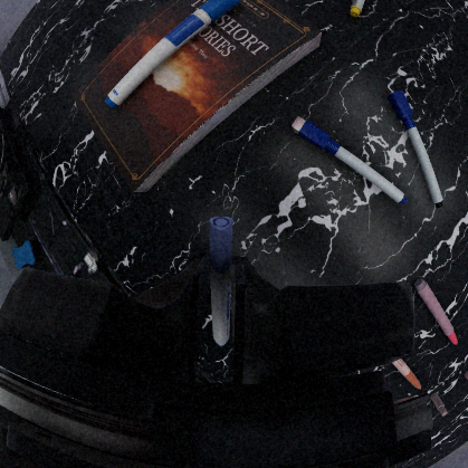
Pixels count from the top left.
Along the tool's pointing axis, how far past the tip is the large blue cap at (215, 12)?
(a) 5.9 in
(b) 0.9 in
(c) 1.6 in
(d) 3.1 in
a
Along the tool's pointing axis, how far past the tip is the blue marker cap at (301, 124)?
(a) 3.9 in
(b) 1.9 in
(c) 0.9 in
a
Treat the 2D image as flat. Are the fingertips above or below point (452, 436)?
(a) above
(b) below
a
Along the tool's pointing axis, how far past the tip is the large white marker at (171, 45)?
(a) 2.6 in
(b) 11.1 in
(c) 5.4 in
c
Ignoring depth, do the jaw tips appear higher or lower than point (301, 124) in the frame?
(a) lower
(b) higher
a
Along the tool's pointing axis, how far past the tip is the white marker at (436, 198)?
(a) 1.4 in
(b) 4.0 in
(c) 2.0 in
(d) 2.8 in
c
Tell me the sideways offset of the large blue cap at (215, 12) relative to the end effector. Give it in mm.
left by 11 mm
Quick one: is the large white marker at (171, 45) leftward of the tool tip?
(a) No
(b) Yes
b
